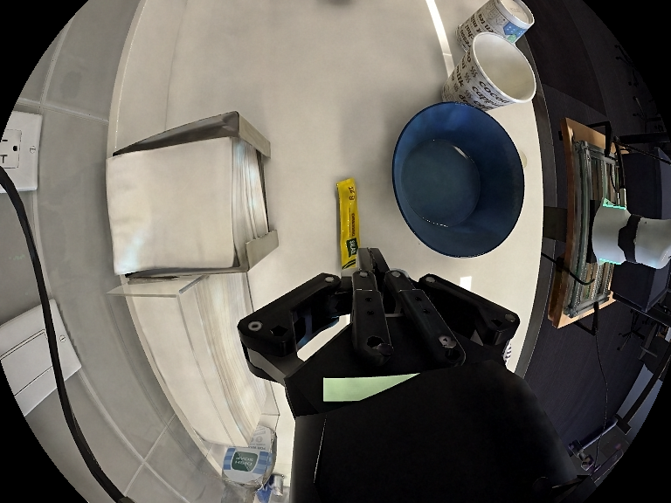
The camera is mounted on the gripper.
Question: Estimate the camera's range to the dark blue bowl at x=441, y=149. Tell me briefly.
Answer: The camera is 277 mm from the dark blue bowl at x=441, y=149.

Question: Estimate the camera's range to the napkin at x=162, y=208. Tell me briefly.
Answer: The camera is 195 mm from the napkin at x=162, y=208.

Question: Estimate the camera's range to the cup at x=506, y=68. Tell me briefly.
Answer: The camera is 182 mm from the cup at x=506, y=68.

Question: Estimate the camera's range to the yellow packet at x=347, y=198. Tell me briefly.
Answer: The camera is 284 mm from the yellow packet at x=347, y=198.

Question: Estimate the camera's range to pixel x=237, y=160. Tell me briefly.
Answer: The camera is 212 mm from pixel x=237, y=160.

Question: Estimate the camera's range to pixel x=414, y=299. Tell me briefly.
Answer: The camera is 99 mm from pixel x=414, y=299.

